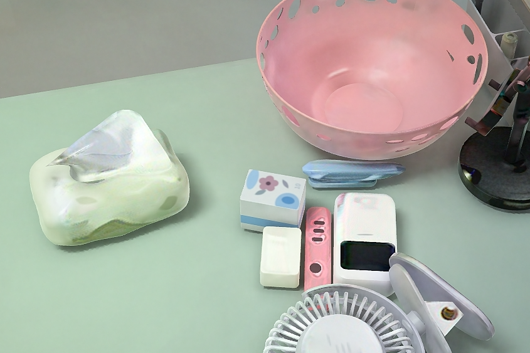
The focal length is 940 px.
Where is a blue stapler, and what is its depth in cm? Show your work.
Pixel: (321, 168)
Edge pixels: (304, 173), (400, 173)
Size in the image = 400 - 304 = 96 px
Real size ≈ 10.8 cm
Distance = focal length · real size / size in the image = 940 · 10.8 / 96 = 105.8 cm
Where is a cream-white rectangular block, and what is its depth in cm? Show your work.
Pixel: (275, 266)
Edge pixels: (278, 287), (282, 227)
Size in the image = √((282 - 278)² + (287 - 227)²) = 60 px
Real size ≈ 6.5 cm
Distance = focal length · real size / size in the image = 940 · 6.5 / 60 = 101.8 cm
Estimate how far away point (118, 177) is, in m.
1.02
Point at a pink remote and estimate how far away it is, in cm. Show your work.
Pixel: (316, 230)
Edge pixels: (304, 249), (331, 249)
Size in the image = 331 - 304 = 27 px
Real size ≈ 2.8 cm
Distance = focal length · real size / size in the image = 940 · 2.8 / 27 = 97.5 cm
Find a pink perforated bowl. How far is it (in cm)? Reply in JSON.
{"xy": [344, 57], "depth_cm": 118.6}
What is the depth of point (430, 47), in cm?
115.7
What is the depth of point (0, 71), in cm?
180.6
